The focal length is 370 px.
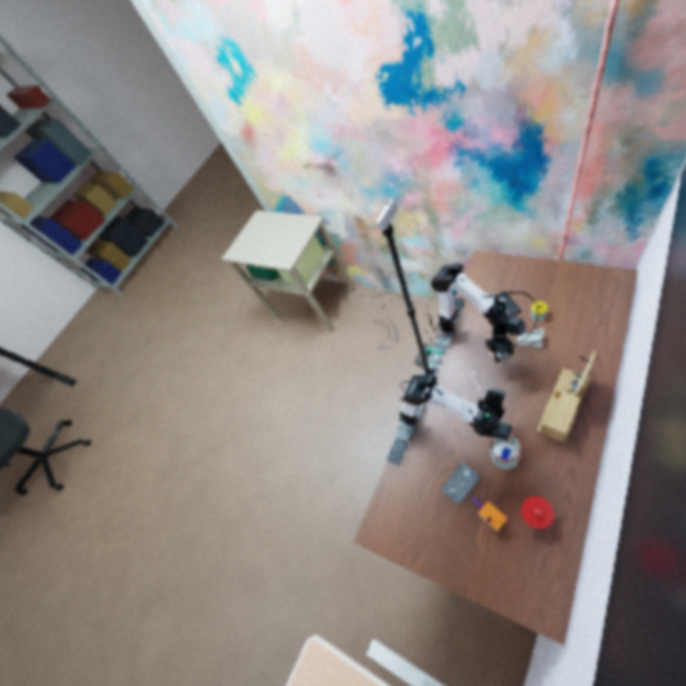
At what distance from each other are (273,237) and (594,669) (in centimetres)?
266.0

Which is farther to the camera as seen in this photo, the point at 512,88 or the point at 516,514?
the point at 512,88

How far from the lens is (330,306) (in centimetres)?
319.7

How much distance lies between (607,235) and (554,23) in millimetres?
953

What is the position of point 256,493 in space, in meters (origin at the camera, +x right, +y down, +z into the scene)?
(-0.556, 1.040, 2.510)

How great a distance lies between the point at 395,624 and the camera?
179.9 cm

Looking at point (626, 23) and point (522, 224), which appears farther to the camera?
point (522, 224)

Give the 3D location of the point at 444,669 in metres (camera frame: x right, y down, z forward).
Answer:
(0.506, 1.622, 1.616)

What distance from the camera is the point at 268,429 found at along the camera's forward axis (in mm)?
2756

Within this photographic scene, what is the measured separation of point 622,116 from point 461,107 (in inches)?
24.89

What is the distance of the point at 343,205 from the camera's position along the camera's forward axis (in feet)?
8.13

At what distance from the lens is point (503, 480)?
1.33 m

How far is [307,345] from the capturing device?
10.007 ft

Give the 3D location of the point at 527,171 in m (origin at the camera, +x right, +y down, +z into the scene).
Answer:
(0.883, -0.795, 1.683)

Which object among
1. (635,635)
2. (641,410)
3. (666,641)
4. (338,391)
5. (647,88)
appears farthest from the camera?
(338,391)

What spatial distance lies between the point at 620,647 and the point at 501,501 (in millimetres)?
670

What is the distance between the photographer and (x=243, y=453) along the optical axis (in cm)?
271.9

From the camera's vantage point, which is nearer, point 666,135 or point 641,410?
point 641,410

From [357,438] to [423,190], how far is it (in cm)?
158.7

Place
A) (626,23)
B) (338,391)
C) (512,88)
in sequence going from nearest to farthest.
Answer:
(626,23), (512,88), (338,391)

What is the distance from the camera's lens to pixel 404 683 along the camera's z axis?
5.419 feet

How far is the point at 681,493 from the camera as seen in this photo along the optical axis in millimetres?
567

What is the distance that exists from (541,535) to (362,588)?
1.19 m
